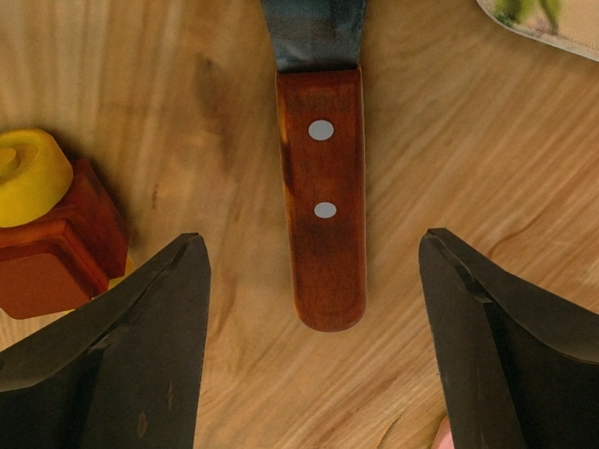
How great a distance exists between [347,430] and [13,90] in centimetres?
25.7

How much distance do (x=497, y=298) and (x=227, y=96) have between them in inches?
4.09

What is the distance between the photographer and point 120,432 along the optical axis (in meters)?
0.090

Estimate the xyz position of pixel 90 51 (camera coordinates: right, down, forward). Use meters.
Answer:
(-0.056, -0.046, 0.161)

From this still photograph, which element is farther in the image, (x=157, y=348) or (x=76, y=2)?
(x=76, y=2)

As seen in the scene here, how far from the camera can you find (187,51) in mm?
161

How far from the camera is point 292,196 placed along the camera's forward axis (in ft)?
0.596

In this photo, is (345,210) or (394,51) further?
(345,210)

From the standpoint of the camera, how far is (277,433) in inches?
13.57

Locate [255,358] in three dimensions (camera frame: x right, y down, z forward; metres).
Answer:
(-0.021, 0.063, 0.282)

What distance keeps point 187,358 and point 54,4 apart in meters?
0.094

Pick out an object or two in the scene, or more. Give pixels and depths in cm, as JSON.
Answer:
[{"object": "scraper", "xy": [321, 249], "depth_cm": 19.9}]

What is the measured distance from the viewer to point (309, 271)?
0.681 ft

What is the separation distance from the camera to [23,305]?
181 millimetres

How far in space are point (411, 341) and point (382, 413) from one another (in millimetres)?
75

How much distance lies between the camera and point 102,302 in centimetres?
10.5

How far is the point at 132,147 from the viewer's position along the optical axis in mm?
186
